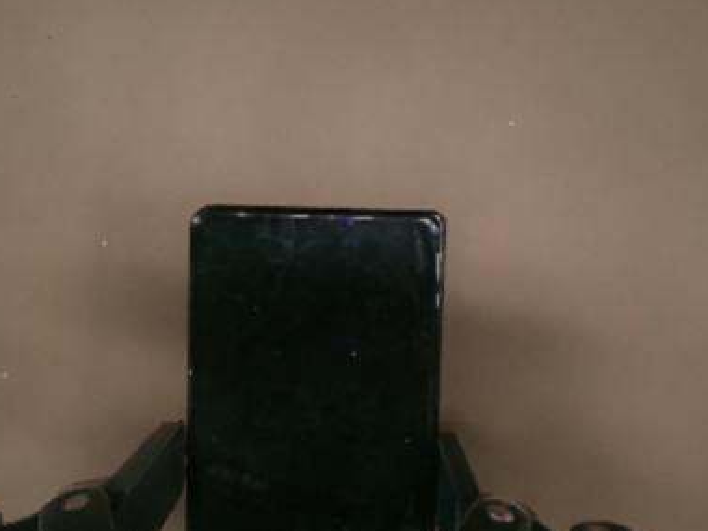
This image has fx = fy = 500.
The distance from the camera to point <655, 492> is 19cm.
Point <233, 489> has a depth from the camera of 14cm.
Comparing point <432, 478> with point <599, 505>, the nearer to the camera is point <432, 478>.
